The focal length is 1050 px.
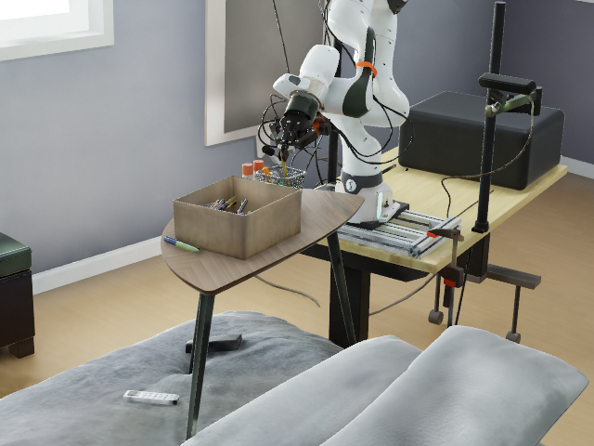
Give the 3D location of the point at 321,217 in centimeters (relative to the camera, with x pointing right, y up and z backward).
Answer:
(6.2, 1.3, -263.9)

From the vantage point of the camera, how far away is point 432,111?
3.633 metres

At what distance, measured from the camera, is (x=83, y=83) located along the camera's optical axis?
14.077 ft

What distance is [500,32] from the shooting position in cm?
293.8

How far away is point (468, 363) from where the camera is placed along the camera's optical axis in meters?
2.357

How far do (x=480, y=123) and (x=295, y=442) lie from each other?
161.4 centimetres

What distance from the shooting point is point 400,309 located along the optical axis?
4.395 meters

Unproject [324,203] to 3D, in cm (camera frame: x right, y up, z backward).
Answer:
(7.1, 5.0, -274.3)

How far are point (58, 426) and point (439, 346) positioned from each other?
3.113 ft

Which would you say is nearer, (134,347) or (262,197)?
(262,197)

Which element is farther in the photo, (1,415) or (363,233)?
(363,233)

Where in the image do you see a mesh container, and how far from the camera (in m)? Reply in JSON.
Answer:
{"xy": [291, 178], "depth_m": 2.576}

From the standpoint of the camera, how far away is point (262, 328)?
312.3 cm

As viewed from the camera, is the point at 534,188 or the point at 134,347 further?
the point at 534,188

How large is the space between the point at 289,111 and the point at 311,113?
56mm

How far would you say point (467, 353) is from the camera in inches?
94.24

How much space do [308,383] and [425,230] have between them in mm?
787

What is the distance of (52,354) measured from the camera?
391.7 centimetres

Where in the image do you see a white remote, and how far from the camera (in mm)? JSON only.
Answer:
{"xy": [170, 400], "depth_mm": 2692}
